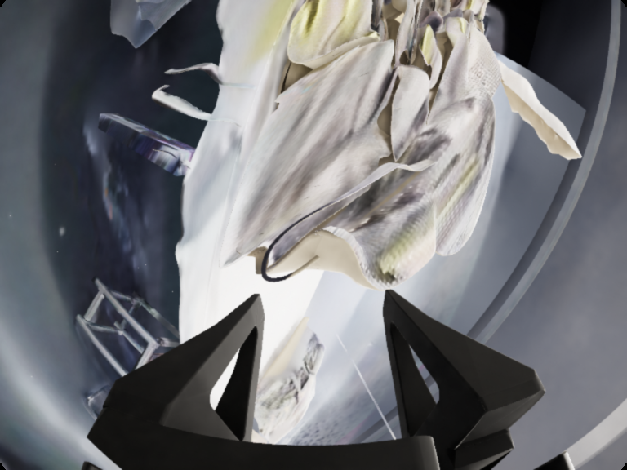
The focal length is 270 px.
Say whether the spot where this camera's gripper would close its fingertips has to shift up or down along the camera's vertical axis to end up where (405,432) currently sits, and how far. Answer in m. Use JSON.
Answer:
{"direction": "down", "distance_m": 0.044}

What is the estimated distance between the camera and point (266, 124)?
347 millimetres

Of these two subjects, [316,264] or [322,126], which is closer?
[316,264]

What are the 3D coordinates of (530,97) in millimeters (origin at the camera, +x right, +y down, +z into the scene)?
(318, -202, 263)

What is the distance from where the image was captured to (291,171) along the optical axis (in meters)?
0.336

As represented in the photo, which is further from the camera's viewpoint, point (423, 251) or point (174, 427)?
point (423, 251)

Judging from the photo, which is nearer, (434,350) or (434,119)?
(434,350)

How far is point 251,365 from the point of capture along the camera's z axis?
9.5cm

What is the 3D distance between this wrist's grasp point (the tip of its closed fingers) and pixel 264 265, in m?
0.116

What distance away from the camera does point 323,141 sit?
1.001ft

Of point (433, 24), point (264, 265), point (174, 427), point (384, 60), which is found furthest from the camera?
point (433, 24)

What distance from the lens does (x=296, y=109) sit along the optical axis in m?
0.320

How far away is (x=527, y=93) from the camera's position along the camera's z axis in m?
0.267

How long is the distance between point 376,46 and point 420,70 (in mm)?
59

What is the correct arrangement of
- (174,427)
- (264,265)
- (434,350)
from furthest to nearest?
(264,265)
(434,350)
(174,427)

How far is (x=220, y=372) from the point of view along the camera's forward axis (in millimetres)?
66

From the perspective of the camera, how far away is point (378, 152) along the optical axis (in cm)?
27.9

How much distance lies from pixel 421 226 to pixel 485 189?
15.6 centimetres

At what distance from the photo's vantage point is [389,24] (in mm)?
310

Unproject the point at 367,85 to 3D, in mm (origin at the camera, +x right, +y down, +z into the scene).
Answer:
(63, -173, 270)

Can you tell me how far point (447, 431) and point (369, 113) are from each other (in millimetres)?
311

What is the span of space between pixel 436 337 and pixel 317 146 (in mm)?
281

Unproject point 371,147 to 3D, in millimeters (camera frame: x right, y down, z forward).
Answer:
(65, -99, 285)

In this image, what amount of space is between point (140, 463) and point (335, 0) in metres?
0.423

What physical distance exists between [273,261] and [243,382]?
8.18 inches

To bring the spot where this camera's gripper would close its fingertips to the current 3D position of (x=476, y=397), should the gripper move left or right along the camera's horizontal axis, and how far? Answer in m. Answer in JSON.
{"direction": "right", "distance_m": 0.028}

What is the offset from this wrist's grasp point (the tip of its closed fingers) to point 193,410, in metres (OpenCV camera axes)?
(-0.032, 0.011, -0.068)
